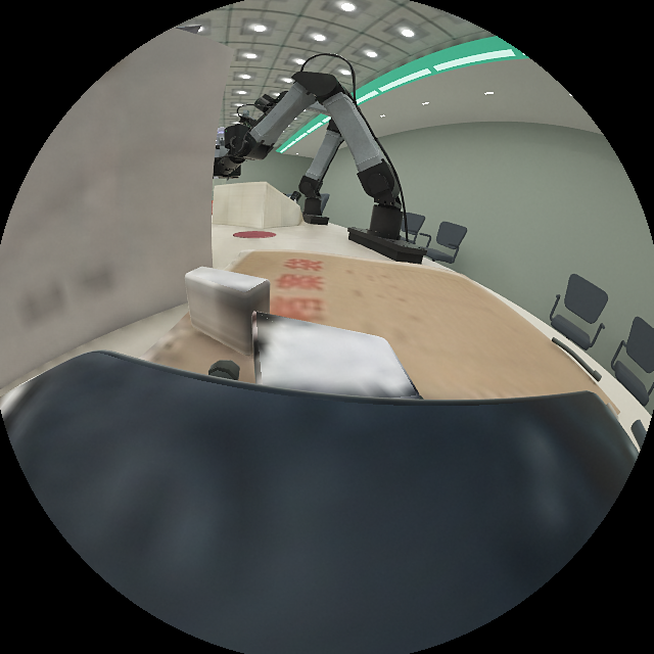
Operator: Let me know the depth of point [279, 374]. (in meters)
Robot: ~0.066 m
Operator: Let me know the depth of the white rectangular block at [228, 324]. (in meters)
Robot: ~0.103 m
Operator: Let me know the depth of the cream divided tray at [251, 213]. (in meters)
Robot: ~0.520 m
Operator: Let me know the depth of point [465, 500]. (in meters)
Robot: ~0.026 m
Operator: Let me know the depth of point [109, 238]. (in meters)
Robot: ~0.089 m
